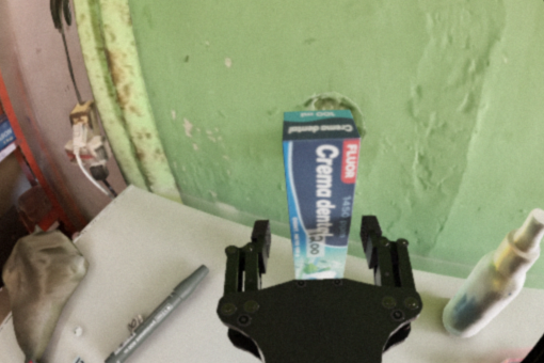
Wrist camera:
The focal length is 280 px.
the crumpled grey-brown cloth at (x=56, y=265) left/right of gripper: Left.
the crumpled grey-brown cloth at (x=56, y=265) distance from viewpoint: 9 in.
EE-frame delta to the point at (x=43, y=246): Left by 13 in / down by 3 in / forward by 1 in.
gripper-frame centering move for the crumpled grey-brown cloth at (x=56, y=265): Left by 12 in / down by 3 in.
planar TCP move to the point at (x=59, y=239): Left by 13 in / down by 3 in.
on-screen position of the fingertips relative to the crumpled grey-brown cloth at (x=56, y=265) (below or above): Above.
